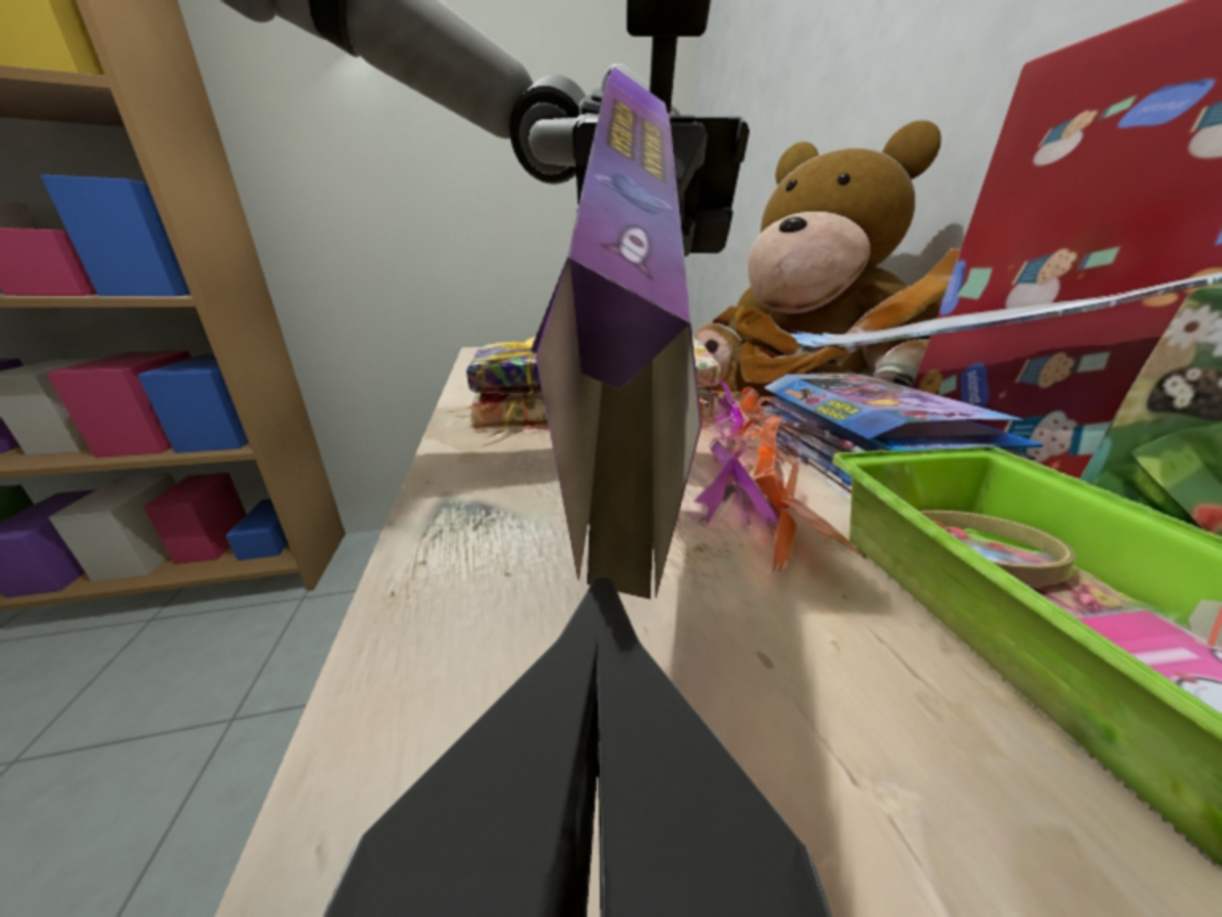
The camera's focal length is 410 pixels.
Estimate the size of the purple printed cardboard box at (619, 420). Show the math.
Real span ≈ 14.4 cm
Edge pixels: (591, 149), (638, 596)
Apparent span = √((638 − 591)² + (596 − 149)²) = 449 px
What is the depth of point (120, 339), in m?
1.211
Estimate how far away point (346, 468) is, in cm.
152.4
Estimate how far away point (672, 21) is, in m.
0.209
